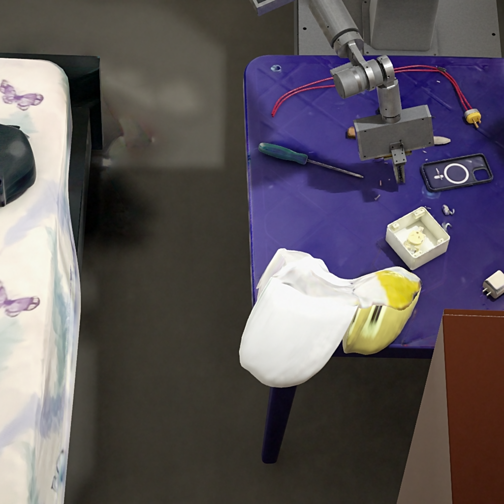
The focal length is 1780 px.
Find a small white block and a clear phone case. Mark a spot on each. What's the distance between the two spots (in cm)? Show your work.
Small white block: at (494, 283), depth ≈ 381.9 cm
Clear phone case: at (456, 174), depth ≈ 400.7 cm
Offset across the image ≈ 24.8 cm
Depth offset = 400.7 − 381.9 = 18.8 cm
Straight-line distance = √(offset across the image² + depth offset²) = √(24.8² + 18.8²) = 31.1 cm
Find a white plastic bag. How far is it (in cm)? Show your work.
Position in the image: (295, 351)
Edge pixels: (255, 303), (338, 344)
Size in pixels = √((338 − 255)² + (344 − 303)²) = 93 px
Real size ≈ 19.0 cm
Depth = focal length × real size ÷ size in pixels = 1780 × 19.0 ÷ 93 = 363.7 cm
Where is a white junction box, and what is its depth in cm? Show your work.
Position in the image: (437, 240)
Edge pixels: (400, 218), (434, 257)
Size in pixels = √((434 − 400)² + (257 − 218)²) = 52 px
Real size ≈ 11.3 cm
Depth = focal length × real size ÷ size in pixels = 1780 × 11.3 ÷ 52 = 386.8 cm
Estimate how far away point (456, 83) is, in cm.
415.1
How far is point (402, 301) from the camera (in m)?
3.751
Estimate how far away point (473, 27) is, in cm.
454.1
